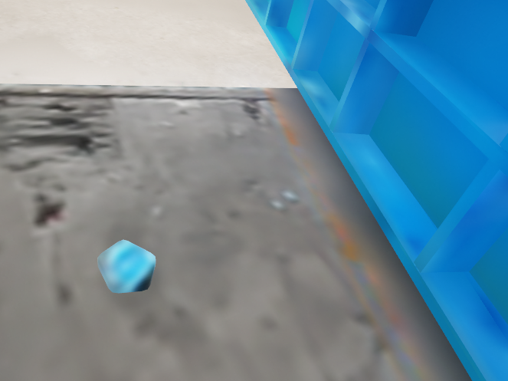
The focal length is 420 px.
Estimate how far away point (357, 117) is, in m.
0.16
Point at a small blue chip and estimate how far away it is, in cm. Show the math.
Position in the image: (130, 264)
Edges: (98, 266), (155, 266)
Span in pixels = 155 - 98 = 57 px
Actual span ≈ 1.6 cm
Distance from the camera = focal length × actual span / span in pixels = 420 × 1.6 / 57 = 11.8 cm
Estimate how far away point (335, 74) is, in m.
0.18
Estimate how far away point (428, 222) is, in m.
0.13
